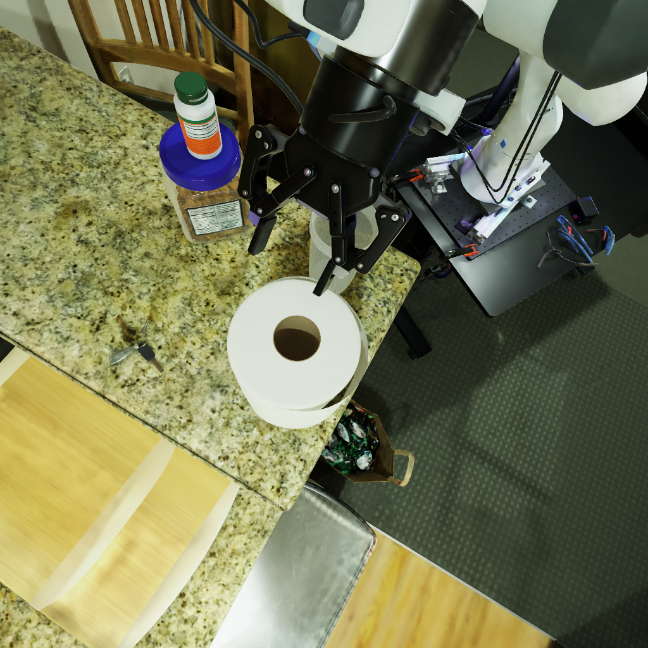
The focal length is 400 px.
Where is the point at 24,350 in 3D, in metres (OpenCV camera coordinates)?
(-0.479, 0.042, 0.636)

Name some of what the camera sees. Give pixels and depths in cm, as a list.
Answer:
- white paper towel roll (300, 367): 38.8 cm
- small bottle (197, 143): 54.2 cm
- key ring (145, 354): 64.5 cm
- power brick (584, 214): 109.4 cm

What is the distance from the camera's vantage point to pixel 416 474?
1582 millimetres

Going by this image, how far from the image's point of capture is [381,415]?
1637 mm

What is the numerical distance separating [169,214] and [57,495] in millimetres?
513

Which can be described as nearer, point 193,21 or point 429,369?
point 193,21

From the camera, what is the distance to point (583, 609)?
150.2 centimetres

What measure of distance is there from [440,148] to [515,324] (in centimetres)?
101.6

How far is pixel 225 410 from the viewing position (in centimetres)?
63.9

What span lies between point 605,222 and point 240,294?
3.506ft

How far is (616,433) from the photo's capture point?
1.730 meters

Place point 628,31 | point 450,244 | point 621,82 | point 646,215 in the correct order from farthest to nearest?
point 646,215 → point 450,244 → point 621,82 → point 628,31

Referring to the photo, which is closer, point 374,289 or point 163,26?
point 374,289

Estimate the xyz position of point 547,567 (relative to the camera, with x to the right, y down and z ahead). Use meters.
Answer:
(0.861, 0.936, 1.533)

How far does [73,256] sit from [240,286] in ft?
0.950

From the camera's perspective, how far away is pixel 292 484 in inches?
24.27

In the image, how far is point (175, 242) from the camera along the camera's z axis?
71.7cm

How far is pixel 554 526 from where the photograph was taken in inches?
62.25
